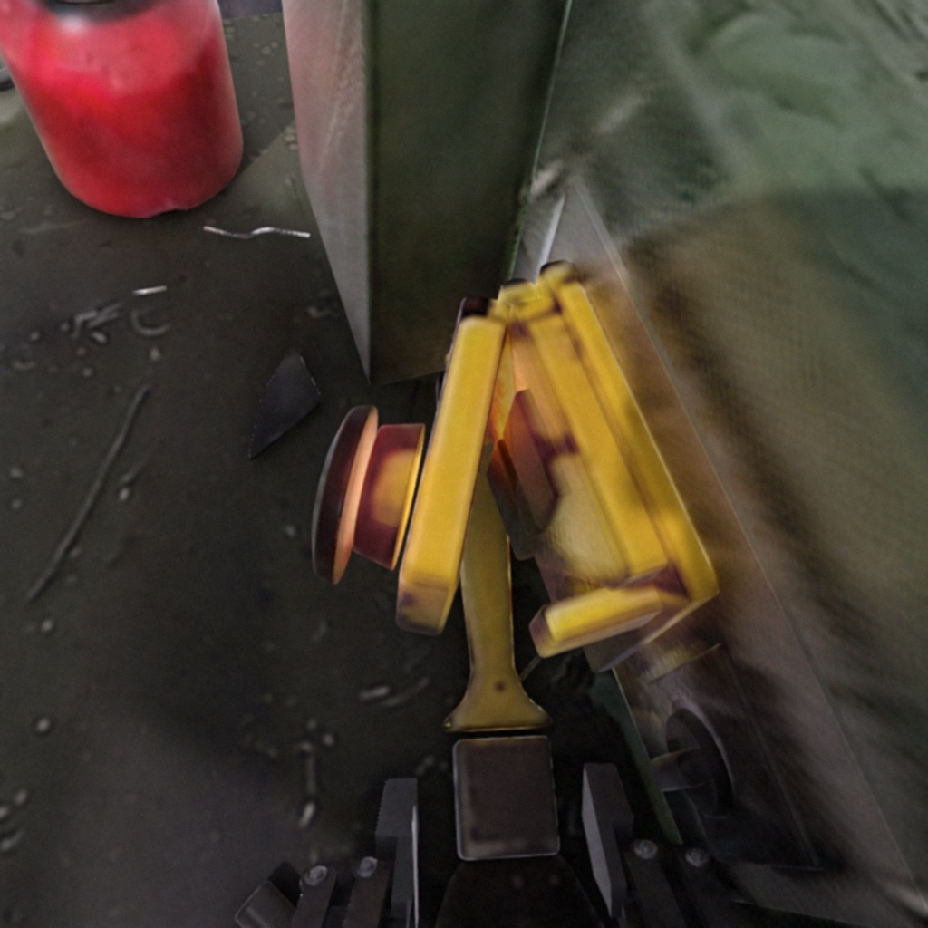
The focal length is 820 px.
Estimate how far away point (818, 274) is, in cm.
9.5
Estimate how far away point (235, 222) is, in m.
0.283
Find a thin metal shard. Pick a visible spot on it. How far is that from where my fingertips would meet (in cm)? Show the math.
Where the fingertips would meet: pixel (500, 801), depth ≈ 19.5 cm
Thin metal shard: pixel (289, 398), depth ≈ 25.4 cm
Ahead = object depth − fingertip depth = 25.4 − 19.5 = 5.9 cm
Right of the fingertips ≈ -6.3 cm
Down from the fingertips ≈ -10.1 cm
Distance = √(ahead² + right² + down²) = √(5.9² + (-6.3)² + (-10.1)²) = 13.3 cm
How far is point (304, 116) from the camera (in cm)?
22.1
